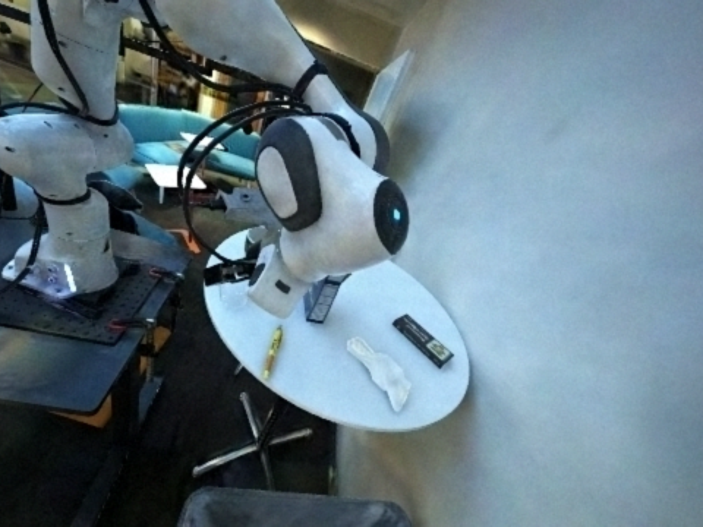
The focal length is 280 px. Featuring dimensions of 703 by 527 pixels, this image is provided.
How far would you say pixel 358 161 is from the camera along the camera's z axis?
0.879 feet

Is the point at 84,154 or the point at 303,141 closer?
the point at 303,141

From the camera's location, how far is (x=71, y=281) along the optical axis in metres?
0.53

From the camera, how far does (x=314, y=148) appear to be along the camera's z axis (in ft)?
0.82

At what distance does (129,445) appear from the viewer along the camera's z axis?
1.00 m

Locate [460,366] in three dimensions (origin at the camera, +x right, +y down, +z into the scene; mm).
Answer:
(266, 265, 767)

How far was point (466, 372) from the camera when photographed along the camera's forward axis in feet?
2.48

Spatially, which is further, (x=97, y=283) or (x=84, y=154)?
(x=97, y=283)

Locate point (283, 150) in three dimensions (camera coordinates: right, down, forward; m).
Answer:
(-0.065, -0.105, 0.246)

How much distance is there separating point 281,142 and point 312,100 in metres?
0.14

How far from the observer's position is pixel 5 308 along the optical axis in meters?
0.48

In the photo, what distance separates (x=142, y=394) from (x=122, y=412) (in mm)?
357

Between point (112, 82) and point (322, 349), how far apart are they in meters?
0.65

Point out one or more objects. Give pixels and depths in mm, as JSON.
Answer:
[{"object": "dark printed bar package", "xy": [441, 353], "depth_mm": 742}]

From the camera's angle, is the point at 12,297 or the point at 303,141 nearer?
the point at 303,141

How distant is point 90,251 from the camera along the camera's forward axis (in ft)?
1.76

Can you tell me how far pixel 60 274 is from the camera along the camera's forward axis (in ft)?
1.72

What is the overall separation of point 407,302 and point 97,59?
36.04 inches
